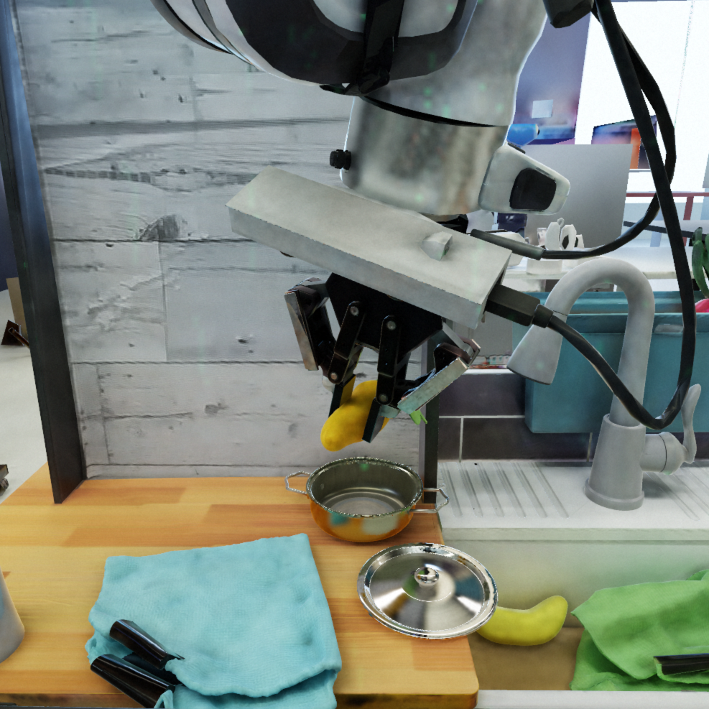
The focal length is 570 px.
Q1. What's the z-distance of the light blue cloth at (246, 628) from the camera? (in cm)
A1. Approximately 36.0 centimetres.

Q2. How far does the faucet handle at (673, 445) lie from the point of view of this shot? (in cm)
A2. Approximately 49.4 centimetres.

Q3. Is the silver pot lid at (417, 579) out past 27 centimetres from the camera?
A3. Yes.

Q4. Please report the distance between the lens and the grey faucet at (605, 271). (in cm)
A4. Approximately 44.0 centimetres.

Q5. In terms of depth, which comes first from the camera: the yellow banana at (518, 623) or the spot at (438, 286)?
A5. The spot at (438, 286).

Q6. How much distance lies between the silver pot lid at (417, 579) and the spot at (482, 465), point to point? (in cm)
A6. Approximately 20.8 centimetres.

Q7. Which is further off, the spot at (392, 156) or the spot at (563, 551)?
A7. The spot at (563, 551).

